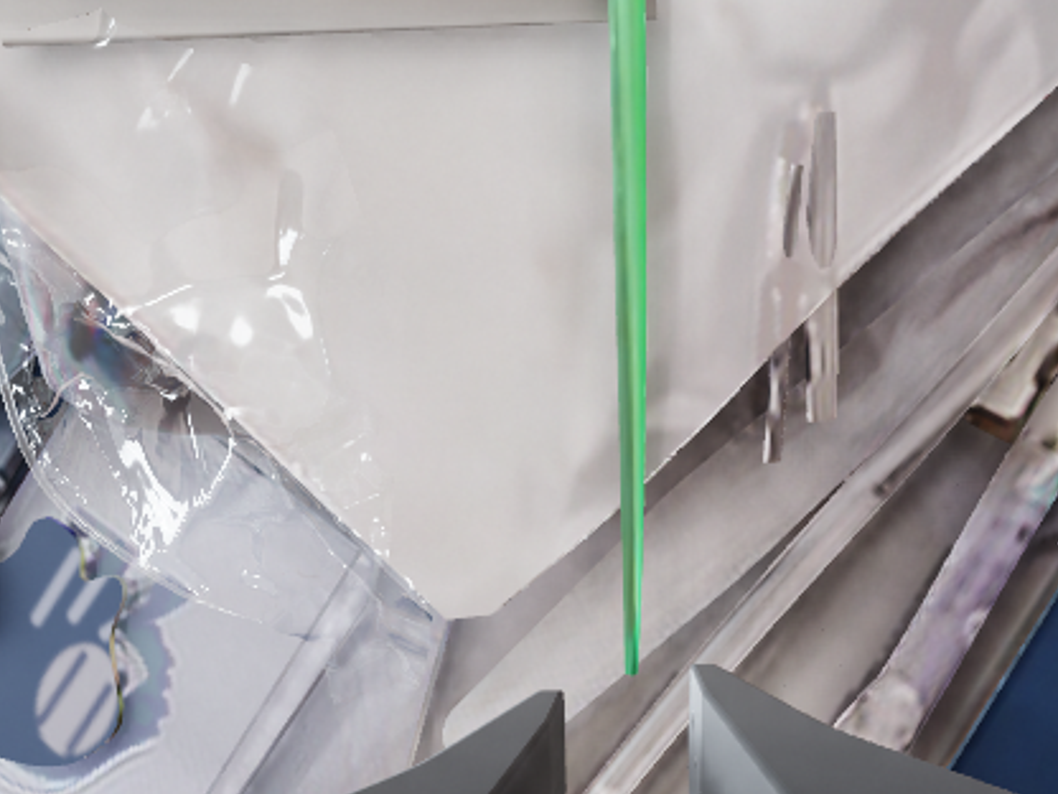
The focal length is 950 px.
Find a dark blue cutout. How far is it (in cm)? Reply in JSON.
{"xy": [39, 675], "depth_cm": 15.4}
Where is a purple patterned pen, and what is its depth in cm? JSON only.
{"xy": [944, 632], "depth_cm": 13.1}
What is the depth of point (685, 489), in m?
0.144
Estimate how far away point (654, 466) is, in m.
0.120
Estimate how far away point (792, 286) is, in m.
0.124
